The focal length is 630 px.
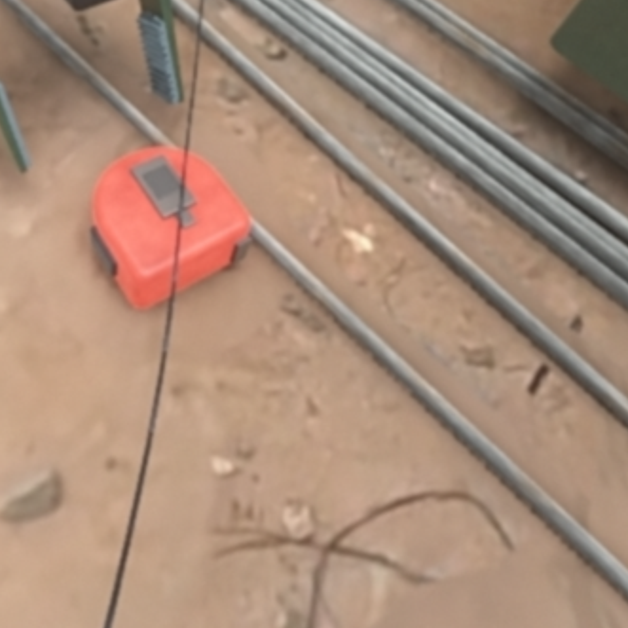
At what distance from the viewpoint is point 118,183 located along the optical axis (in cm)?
28.8

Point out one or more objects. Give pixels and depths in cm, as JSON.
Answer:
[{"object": "red tape measure", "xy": [139, 177], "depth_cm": 28.9}]

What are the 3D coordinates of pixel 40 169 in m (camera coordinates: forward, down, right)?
(0.321, -0.080, -0.152)

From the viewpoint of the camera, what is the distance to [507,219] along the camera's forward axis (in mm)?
392

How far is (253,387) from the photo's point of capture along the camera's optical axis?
1.000 feet

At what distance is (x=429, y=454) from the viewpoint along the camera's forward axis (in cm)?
32.1

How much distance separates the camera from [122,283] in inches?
11.72

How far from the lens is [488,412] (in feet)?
1.110

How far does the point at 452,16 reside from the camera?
441mm

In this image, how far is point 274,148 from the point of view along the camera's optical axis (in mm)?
366
